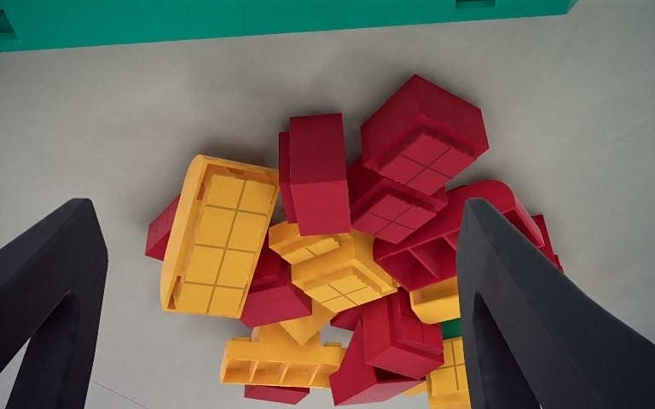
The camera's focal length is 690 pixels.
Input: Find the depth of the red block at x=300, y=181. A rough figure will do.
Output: 23cm
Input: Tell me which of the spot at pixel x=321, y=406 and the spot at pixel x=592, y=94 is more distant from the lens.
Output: The spot at pixel x=321, y=406
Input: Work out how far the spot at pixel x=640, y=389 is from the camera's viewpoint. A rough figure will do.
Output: 6cm
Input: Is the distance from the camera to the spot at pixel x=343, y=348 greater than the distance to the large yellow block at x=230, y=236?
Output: Yes
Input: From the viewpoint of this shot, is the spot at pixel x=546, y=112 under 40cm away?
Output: Yes
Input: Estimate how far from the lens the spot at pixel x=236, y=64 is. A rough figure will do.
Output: 23cm
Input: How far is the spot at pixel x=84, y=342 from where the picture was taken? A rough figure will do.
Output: 11cm
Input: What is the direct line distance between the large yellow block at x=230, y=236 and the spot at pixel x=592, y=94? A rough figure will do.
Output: 14cm
